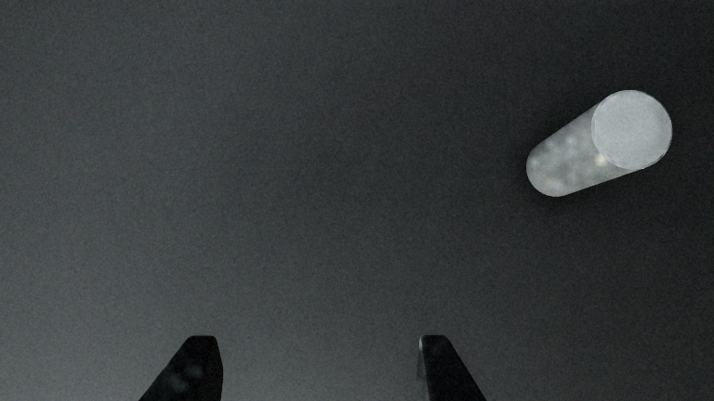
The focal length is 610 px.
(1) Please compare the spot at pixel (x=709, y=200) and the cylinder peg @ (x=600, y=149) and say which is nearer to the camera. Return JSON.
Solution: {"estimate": "cylinder peg @ (x=600, y=149)"}
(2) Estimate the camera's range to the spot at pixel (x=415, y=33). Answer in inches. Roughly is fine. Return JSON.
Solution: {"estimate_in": 7}
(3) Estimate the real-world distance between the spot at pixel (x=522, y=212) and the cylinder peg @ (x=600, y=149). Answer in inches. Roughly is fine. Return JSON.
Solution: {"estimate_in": 2}
